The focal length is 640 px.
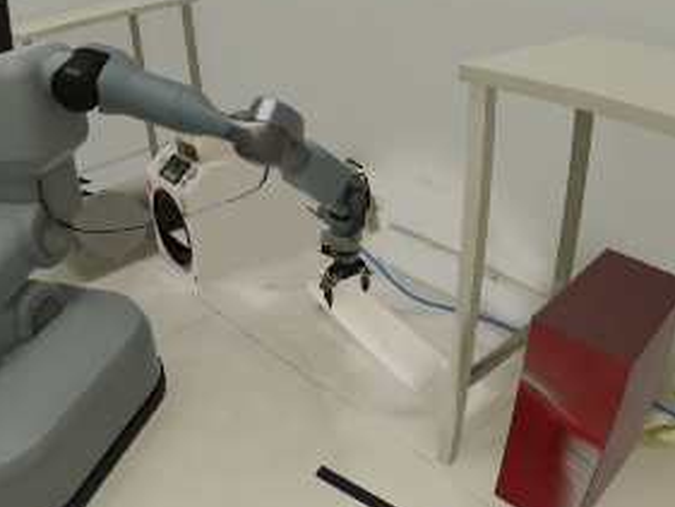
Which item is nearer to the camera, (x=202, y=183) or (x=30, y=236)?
(x=30, y=236)

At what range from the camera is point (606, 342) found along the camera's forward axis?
2.846 feet

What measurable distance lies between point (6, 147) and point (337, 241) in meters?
0.74

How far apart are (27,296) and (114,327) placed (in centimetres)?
18.5

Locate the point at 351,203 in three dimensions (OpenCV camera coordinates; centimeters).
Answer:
(3.2, -10.9, 136.8)

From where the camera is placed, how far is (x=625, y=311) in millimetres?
935

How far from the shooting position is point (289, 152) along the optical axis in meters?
1.14

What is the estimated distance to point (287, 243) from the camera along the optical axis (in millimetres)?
1939

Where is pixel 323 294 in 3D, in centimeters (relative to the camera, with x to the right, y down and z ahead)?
(-3.6, 10.1, 156.6)

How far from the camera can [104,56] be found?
1.05 metres

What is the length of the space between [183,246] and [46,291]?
0.74m

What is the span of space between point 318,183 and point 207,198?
1.820 feet

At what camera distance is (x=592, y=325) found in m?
0.91

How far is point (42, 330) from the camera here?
1.17 m

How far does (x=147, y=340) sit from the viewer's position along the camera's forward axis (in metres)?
1.24

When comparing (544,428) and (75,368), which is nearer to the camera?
(544,428)

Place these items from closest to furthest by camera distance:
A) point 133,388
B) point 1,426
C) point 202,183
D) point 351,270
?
1. point 1,426
2. point 133,388
3. point 351,270
4. point 202,183
